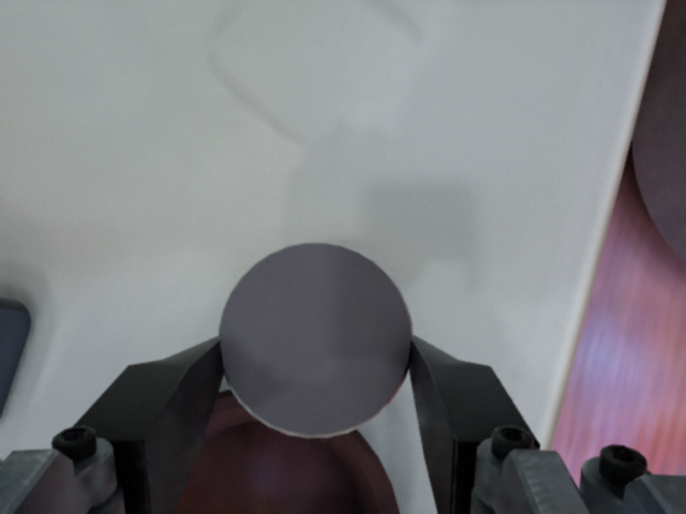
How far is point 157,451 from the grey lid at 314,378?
47 millimetres.
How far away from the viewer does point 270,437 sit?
179 millimetres.
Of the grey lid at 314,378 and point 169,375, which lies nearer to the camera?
Point 169,375.
